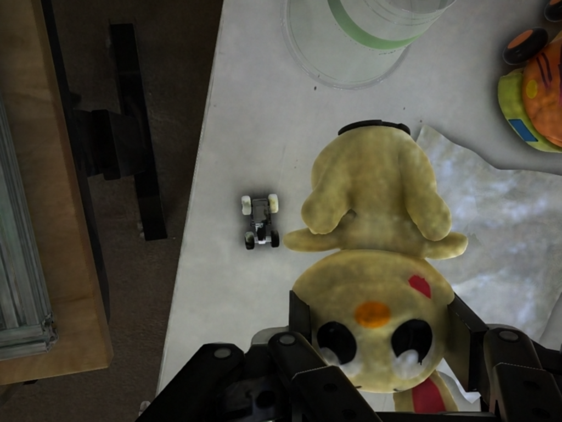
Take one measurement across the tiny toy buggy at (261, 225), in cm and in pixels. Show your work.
True size ≈ 3.3 cm
Edge pixels: (259, 198), (263, 243)
Apparent size = sqrt((263 - 259)^2 + (243 - 198)^2) = 45 px
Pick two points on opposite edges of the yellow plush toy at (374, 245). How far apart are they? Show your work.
True size ≈ 9.6 cm
Edge pixels: (367, 391), (381, 120)
Apparent size = sqrt((381 - 367)^2 + (391 - 120)^2) = 271 px
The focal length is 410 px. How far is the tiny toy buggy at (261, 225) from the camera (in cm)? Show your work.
Depth = focal length * true size / apparent size = 410 * 3.3 / 45 = 30.1 cm
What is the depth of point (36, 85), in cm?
46.4
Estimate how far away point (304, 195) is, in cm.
29.9
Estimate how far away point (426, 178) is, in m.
0.148
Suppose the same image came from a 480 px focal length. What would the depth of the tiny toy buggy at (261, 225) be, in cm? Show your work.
Depth = focal length * true size / apparent size = 480 * 3.3 / 45 = 35.2 cm
